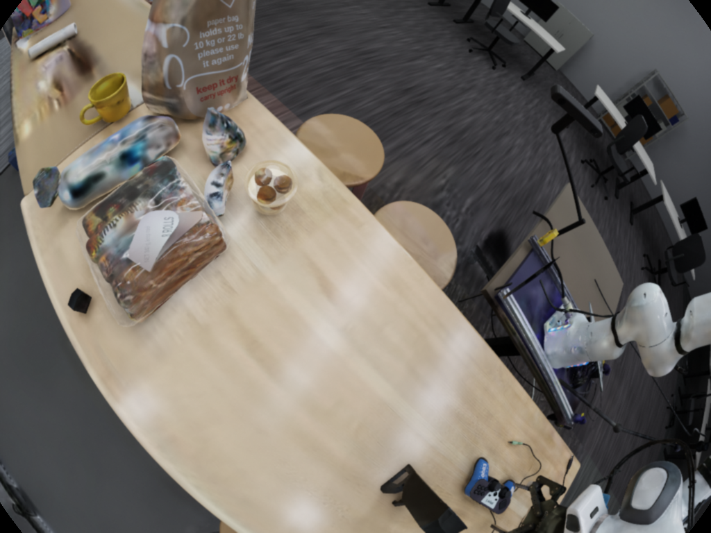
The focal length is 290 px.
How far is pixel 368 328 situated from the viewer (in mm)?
494

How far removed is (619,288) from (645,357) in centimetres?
83.9

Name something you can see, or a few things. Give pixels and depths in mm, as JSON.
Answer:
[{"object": "small packet", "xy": [216, 146], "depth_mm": 449}, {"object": "packaged food", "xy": [150, 223], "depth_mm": 343}, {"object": "gamepad", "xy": [489, 488], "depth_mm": 424}, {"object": "yellow mug", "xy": [107, 103], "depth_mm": 384}, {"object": "elongated wrapped package", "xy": [156, 139], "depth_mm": 409}]

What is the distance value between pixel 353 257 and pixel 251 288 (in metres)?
0.186

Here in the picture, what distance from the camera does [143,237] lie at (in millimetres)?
336

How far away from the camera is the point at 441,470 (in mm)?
452

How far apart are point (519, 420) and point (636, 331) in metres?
0.345

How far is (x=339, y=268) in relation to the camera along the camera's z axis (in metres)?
0.510

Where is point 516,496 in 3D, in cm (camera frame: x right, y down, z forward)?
(38.3, 54.8, 47.4)

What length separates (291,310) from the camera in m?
0.465

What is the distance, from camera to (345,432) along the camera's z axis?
431 mm

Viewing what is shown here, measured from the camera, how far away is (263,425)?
1.306 ft

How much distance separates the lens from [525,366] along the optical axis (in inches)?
68.03

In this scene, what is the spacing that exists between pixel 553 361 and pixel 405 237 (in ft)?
1.997

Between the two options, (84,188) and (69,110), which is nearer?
(84,188)

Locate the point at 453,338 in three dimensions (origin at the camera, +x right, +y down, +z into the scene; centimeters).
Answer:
(18.9, 13.9, 53.7)

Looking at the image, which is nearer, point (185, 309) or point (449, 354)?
point (185, 309)
